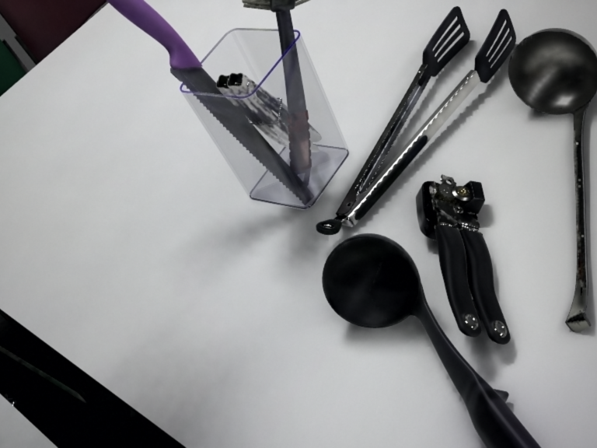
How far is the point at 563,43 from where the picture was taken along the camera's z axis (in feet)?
2.951

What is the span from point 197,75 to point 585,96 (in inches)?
15.68

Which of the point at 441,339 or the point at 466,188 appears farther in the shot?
the point at 466,188

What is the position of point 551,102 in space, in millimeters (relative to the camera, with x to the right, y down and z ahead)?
(262, -126, 919)

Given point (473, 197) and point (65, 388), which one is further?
point (65, 388)

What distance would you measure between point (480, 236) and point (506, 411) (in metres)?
0.199

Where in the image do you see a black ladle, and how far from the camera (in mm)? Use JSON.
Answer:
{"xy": [382, 278], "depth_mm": 816}

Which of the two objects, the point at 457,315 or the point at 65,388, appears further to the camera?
the point at 65,388

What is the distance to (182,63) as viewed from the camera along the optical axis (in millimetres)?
911

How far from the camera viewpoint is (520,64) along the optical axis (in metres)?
0.915

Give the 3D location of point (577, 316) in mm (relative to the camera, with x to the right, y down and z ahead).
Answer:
(224, 74, 713)

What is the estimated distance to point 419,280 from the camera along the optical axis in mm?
765

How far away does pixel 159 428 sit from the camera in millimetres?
829

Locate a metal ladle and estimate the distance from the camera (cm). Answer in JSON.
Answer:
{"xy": [545, 51], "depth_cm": 91.2}

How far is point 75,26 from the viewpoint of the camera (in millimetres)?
2077

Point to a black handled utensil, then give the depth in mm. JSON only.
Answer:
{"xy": [455, 263], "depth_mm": 767}

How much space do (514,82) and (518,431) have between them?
1.335 feet

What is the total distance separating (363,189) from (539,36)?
23.5 centimetres

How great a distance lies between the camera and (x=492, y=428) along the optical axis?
2.156 ft

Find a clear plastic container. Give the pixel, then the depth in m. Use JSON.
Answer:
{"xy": [270, 123], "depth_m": 0.876}

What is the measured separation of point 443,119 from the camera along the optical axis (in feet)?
3.110
